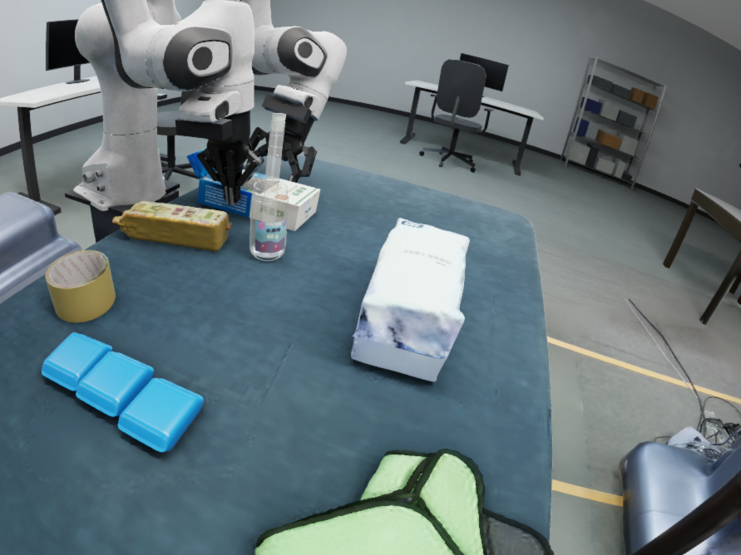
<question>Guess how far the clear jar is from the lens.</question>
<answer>Maybe 0.55 metres.</answer>
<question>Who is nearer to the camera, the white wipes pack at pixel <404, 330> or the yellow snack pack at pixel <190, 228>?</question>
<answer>Looks like the white wipes pack.</answer>
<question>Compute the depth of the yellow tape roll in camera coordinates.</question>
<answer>The camera is 0.45 metres from the yellow tape roll.</answer>
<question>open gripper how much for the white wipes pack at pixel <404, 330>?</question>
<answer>About 0.10 metres, judging by the image.</answer>
